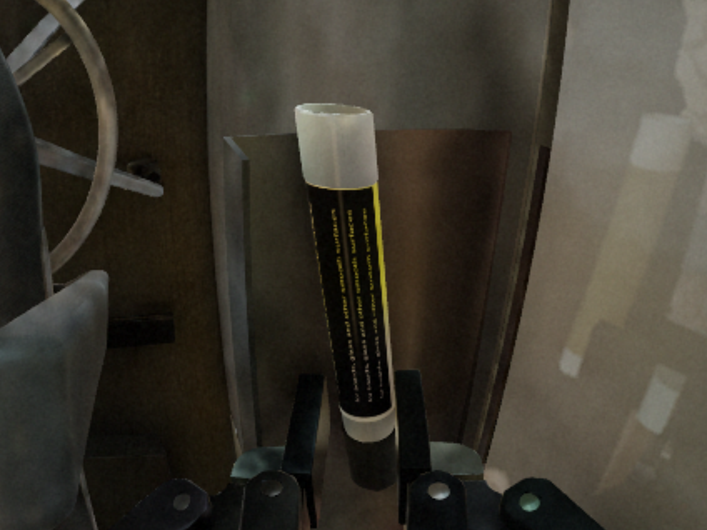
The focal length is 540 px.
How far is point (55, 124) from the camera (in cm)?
84.0
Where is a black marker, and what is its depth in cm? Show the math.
Pixel: (350, 294)
Endpoints: (318, 274), (385, 268)
Size in the image = sqrt((385 - 318)^2 + (274 - 268)^2) = 67 px
Actual size ≈ 1.7 cm
Depth = focal length * actual size / size in the image = 540 * 1.7 / 67 = 13.7 cm
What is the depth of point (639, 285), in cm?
11.1
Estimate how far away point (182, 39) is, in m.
0.88
